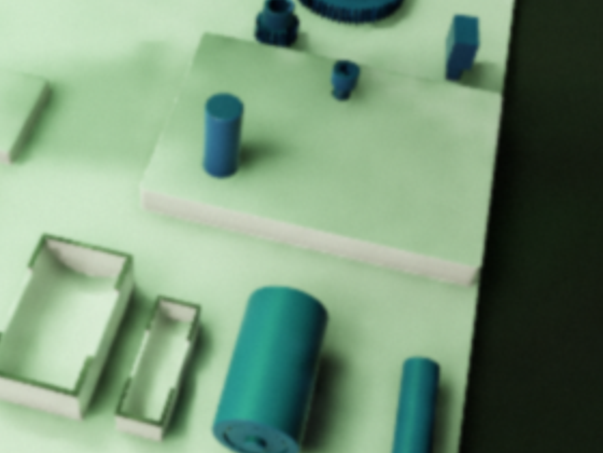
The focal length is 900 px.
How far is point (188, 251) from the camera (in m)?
0.390
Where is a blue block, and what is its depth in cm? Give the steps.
Location: (468, 37)
Edge pixels: (463, 15), (463, 68)
Span in the image = 68 - 15 = 53 px
Real span ≈ 2.6 cm
Distance = focal length · real span / span in the image = 900 · 2.6 / 53 = 44.2 cm
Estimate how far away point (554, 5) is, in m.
0.499
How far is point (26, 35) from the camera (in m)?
0.462
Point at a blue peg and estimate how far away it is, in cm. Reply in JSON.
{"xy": [220, 117], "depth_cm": 36.8}
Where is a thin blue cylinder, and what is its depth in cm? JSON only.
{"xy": [418, 369], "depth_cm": 34.5}
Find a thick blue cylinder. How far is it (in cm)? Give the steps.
Location: (268, 369)
Edge pixels: (230, 362), (314, 383)
Span in the image = √((314 - 230)² + (383 - 362)²) = 87 px
Real span ≈ 3.2 cm
Distance = focal length · real span / span in the image = 900 · 3.2 / 87 = 33.1 cm
